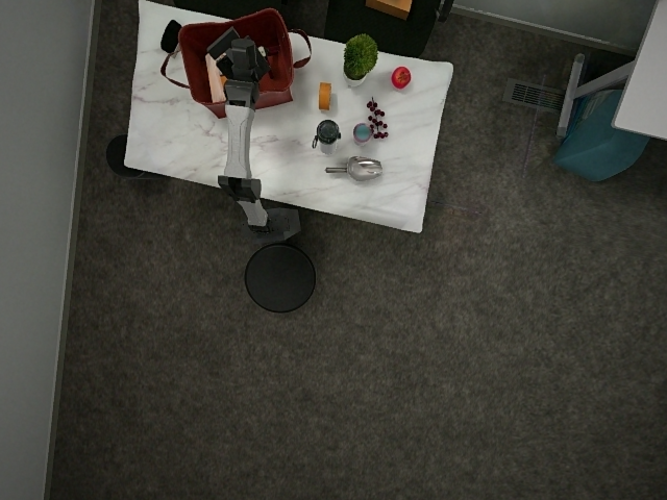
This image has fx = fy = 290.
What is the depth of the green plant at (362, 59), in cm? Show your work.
Real size: about 10.8 cm
Edges: (345, 59), (377, 59)
Apparent size = 377 - 345 = 32 px
Distance = focal length * real size / apparent size = 290 * 10.8 / 32 = 97.9 cm
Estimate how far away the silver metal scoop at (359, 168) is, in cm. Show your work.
Real size: about 24.1 cm
Edges: (325, 168), (382, 168)
Apparent size = 382 - 325 = 57 px
Distance = focal length * real size / apparent size = 290 * 24.1 / 57 = 122.6 cm
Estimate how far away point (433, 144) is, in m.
1.211
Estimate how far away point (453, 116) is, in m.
1.889
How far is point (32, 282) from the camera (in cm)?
172.8
